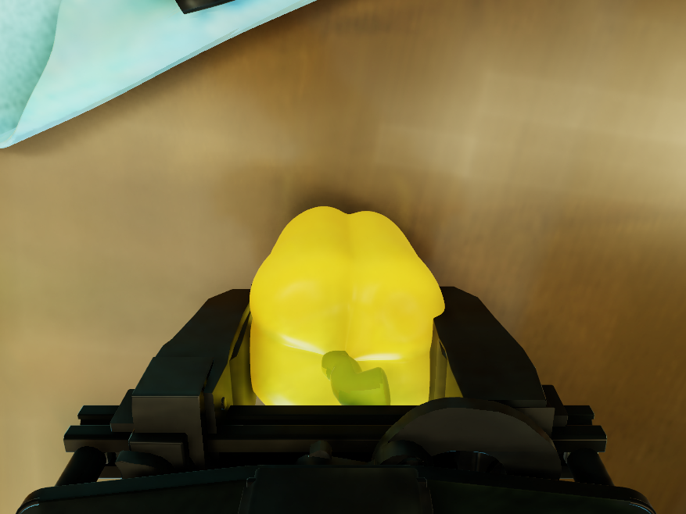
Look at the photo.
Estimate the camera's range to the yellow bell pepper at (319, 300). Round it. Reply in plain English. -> Seen from the camera, the yellow bell pepper at (319, 300) lies at a depth of 5 inches.
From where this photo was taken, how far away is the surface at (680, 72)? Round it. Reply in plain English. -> The depth of the surface at (680, 72) is 7 inches.
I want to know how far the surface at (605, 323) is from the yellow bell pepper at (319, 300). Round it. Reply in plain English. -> distance from the surface at (605, 323) to the yellow bell pepper at (319, 300) is roughly 4 inches
